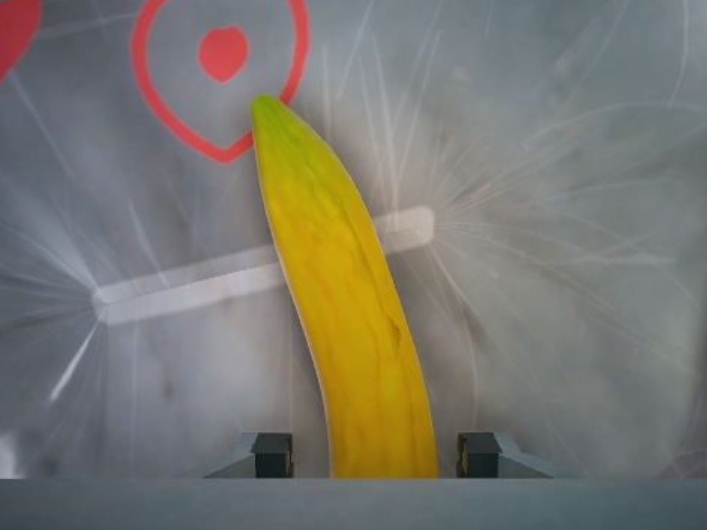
hey which is further back, pixel column 572, row 484 or pixel column 269, row 161
pixel column 269, row 161
hey which is further back, pixel column 182, row 461 or the yellow banana @ column 367, row 310
pixel column 182, row 461
hey which is further back, pixel column 407, row 526 or pixel column 628, row 316
pixel column 628, row 316
hey which is further back, pixel column 662, row 494 or pixel column 83, row 75
pixel column 83, row 75
Please determine how far apart pixel column 182, row 461 and the yellow banana @ column 367, row 310 are. Report lengths in inches.
3.1
